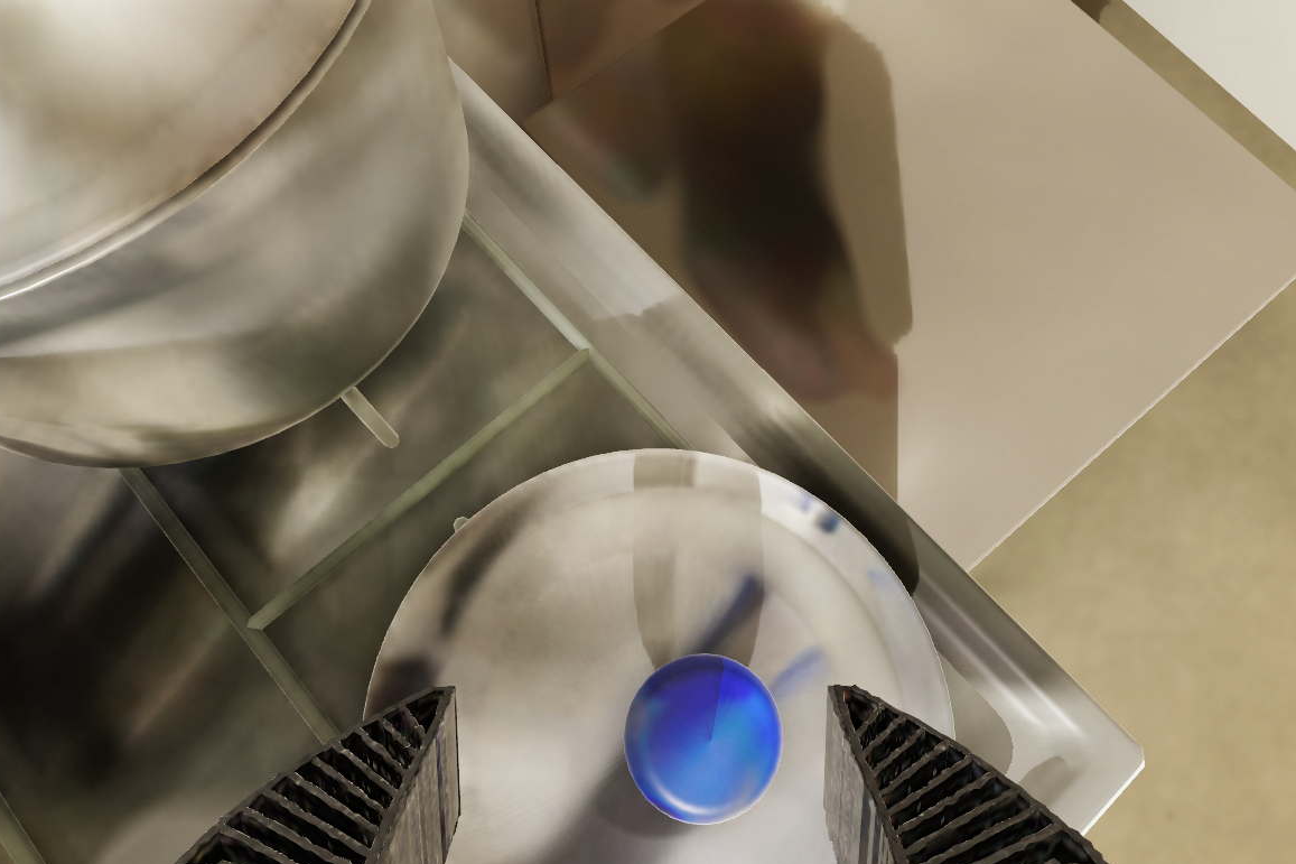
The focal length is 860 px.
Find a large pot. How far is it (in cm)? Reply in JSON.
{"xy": [208, 353], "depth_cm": 22.1}
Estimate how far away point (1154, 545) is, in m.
1.14
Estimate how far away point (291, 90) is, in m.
0.17
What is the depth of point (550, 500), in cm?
27.8
